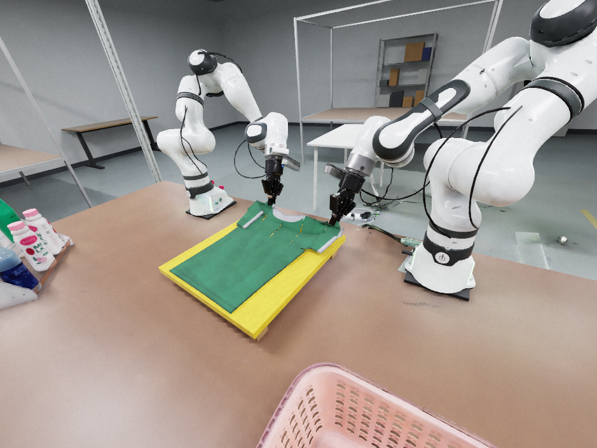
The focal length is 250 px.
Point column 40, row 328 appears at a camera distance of 70 centimetres.
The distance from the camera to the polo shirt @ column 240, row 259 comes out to 78 centimetres.
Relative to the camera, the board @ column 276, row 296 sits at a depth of 65 centimetres.
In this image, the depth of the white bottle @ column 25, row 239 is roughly 85 centimetres.
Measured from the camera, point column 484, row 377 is 52 centimetres away.
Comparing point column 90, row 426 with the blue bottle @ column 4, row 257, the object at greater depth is the blue bottle @ column 4, row 257.
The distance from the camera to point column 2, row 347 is 65 centimetres.
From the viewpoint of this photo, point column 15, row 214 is 92 centimetres away.
